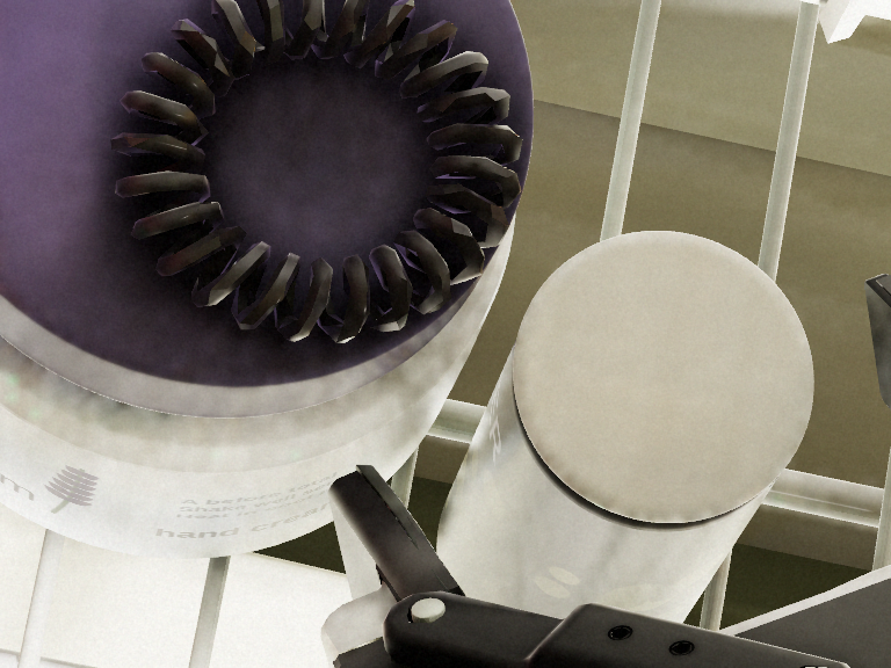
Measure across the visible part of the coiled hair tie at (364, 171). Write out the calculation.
Actual size ≈ 4.8 cm
Opposite edges: (154, 171), (514, 171)
Apparent size = 514 - 154 = 360 px
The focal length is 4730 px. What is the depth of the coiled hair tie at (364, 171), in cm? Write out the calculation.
Distance from the camera = focal length · actual size / apparent size = 4730 · 4.8 / 360 = 63.1 cm
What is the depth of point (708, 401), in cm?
63.7
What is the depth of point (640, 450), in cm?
63.3
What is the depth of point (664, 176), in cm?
143.5
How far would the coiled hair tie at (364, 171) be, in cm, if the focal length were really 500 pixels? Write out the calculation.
Distance from the camera = focal length · actual size / apparent size = 500 · 4.8 / 360 = 6.7 cm
